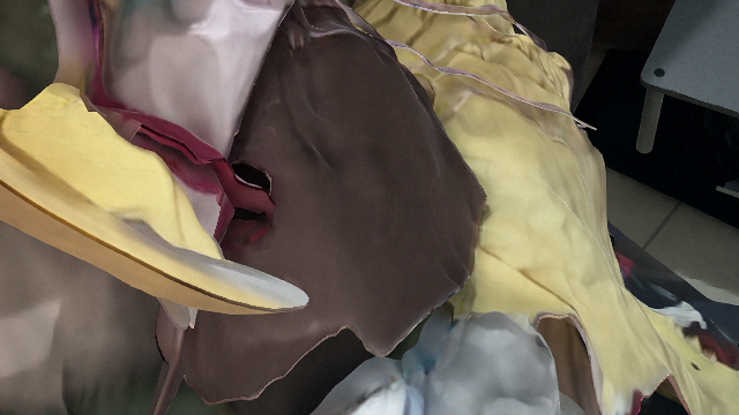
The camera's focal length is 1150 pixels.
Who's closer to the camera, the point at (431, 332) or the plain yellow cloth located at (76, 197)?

plain yellow cloth located at (76, 197)

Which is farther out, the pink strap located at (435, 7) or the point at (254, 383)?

pink strap located at (435, 7)

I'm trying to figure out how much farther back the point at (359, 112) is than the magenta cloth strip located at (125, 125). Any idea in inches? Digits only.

4.5

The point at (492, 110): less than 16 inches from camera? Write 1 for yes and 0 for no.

0

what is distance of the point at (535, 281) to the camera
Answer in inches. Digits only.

27.6

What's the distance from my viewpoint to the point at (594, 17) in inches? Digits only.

55.0

